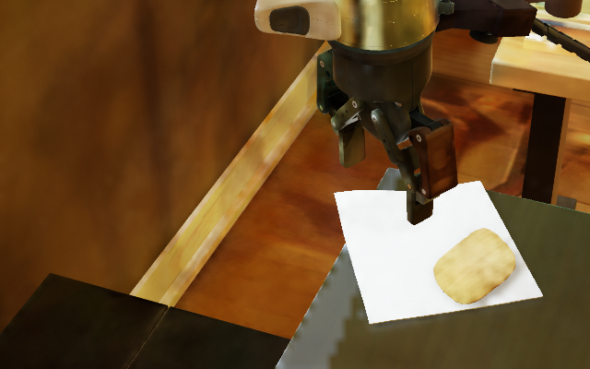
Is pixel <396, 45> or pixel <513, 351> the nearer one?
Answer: pixel <396, 45>
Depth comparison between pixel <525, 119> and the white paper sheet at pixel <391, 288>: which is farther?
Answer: pixel <525, 119>
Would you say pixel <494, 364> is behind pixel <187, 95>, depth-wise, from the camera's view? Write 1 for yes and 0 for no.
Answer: 0
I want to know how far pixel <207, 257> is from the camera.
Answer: 2.36 m
